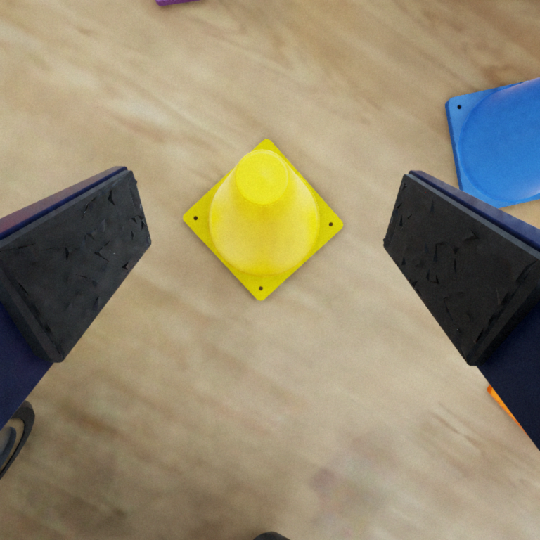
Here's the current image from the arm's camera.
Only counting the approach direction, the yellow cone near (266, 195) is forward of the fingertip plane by 3.9 centimeters.
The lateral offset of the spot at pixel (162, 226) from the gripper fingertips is 11.8 centimeters left.
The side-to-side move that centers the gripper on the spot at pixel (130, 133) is 15.0 centimeters left.
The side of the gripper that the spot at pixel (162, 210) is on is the left.
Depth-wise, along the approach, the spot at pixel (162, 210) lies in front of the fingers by 19.7 centimeters.
